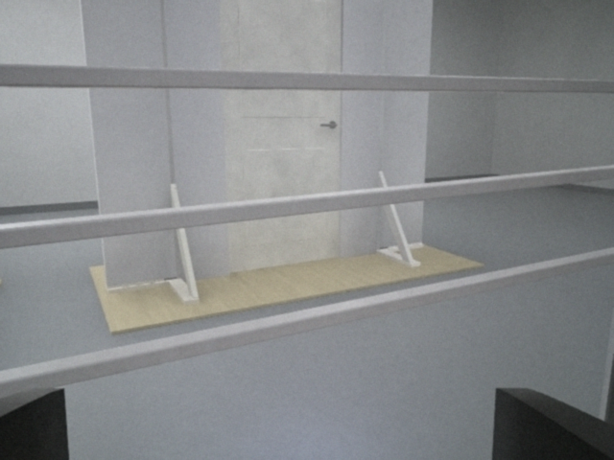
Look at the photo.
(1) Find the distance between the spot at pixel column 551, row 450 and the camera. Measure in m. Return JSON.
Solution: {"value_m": 0.080}
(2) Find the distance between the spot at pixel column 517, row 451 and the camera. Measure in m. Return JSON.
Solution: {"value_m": 0.091}
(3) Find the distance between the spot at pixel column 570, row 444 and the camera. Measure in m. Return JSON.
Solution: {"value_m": 0.075}
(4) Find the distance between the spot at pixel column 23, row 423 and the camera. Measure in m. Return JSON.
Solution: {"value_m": 0.087}
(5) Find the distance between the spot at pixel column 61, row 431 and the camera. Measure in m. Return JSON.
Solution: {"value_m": 0.100}
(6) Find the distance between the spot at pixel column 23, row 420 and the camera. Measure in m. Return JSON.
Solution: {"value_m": 0.087}
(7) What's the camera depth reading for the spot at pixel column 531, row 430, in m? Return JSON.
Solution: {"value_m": 0.086}
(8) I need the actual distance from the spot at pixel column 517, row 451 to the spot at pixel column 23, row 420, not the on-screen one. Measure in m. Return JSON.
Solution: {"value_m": 0.087}
